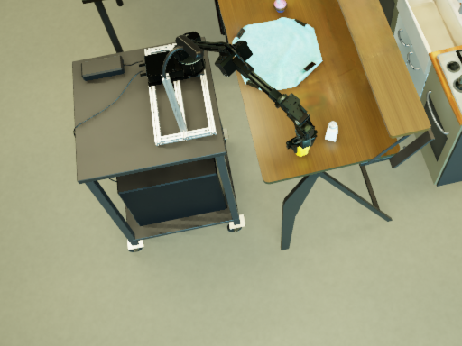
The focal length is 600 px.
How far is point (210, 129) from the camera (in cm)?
188.5
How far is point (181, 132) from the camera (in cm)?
188.4
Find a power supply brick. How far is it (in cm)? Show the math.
Position in the image: (107, 68)
Edges: (81, 72), (122, 64)
Size in the image = sqrt((122 - 81)^2 + (72 - 64)^2) = 42 px
Physical size ≈ 14.0 cm
Distance = focal length * physical size / size in the image = 600 * 14.0 / 42 = 200.0 cm
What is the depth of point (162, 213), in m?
2.33
